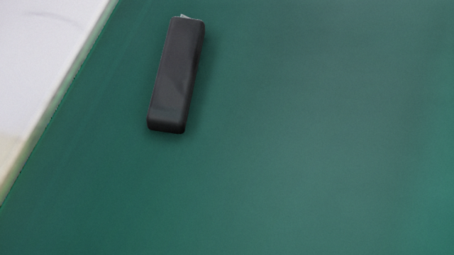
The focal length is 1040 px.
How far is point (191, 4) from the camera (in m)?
0.718
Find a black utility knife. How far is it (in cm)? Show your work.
Position in the image: (179, 64)
Endpoints: (157, 70), (195, 78)
Size in the image = √((195 − 157)² + (78 − 70)²) = 39 px
Actual size ≈ 2.4 cm
Depth = focal length × actual size ÷ size in the image = 1040 × 2.4 ÷ 39 = 64.0 cm
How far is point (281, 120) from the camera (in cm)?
63.4
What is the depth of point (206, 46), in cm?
68.4
